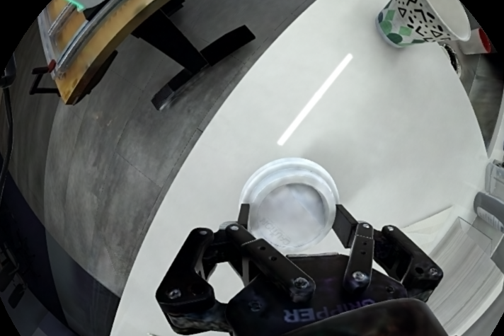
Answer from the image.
Query: In the wrist cam, what up/down offset separates the end effector's pointing axis from the patterned paper cup at (393,22)? Measure in centimetres. Round it.
Result: 21 cm up
Query: How far left/right must the TCP travel to sit in line with the patterned paper cup at (393,22)? Measure in centimetres. Round it.
Result: 13 cm right
Query: Given the gripper's current pointing direction, how far ahead of the fingertips is the patterned paper cup at (393,22)? Measure in centimetres. Round it.
Result: 3 cm
